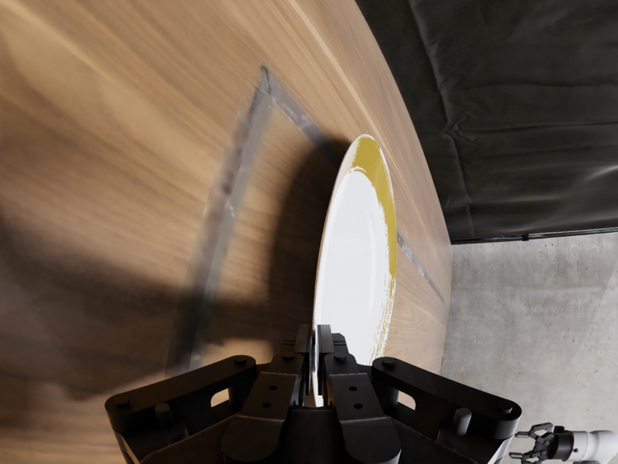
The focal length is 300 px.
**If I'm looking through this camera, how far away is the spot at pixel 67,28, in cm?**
about 6.9cm

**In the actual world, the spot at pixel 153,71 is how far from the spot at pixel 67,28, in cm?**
about 4.7cm

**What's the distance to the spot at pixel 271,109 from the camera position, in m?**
about 0.180m

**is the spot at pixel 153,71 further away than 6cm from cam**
yep

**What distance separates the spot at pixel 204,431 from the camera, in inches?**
about 2.5in

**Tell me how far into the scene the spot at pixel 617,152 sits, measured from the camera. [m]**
about 0.391m

